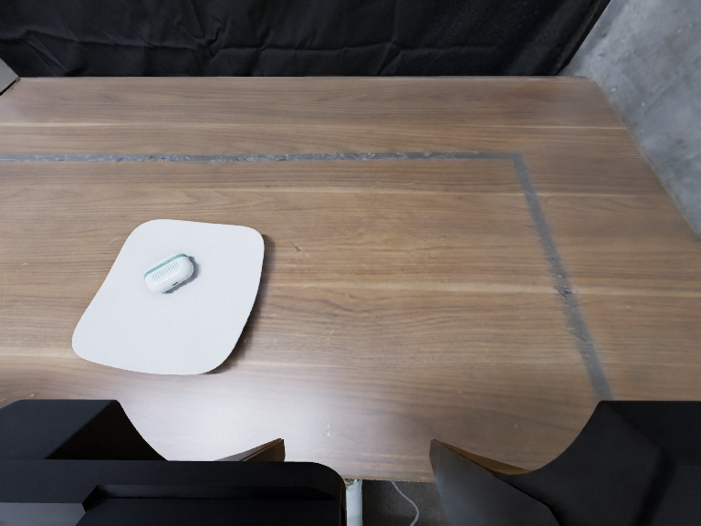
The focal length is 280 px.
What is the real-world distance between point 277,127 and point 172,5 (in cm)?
31.8

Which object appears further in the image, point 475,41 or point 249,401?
point 475,41

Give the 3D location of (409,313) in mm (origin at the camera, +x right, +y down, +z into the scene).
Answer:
(79, 68, 371)

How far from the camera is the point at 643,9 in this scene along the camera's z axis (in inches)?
20.48

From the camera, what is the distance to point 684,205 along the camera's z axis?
0.442 m

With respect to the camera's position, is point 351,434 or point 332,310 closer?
point 351,434

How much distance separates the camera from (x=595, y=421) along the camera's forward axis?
0.047 metres

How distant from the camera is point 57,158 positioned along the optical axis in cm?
52.4

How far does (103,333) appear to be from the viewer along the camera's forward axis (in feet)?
1.144

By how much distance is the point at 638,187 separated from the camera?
46.4 centimetres

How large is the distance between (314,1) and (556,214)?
0.590m

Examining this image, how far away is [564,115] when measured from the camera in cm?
55.4

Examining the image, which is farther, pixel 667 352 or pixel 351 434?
pixel 667 352

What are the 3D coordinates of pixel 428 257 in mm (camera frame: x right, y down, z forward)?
(116, -7, 409)

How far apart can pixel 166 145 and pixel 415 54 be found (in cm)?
55.5

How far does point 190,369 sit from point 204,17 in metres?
0.677

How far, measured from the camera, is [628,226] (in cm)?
42.9

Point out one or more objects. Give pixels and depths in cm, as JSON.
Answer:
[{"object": "white earbud case", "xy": [163, 273], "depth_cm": 37.3}, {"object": "white dish", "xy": [140, 337], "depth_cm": 35.1}]
